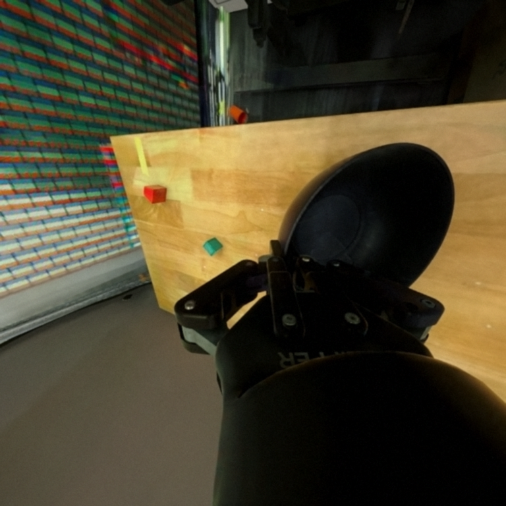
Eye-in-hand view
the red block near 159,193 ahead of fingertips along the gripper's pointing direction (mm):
326
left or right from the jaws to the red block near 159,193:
left
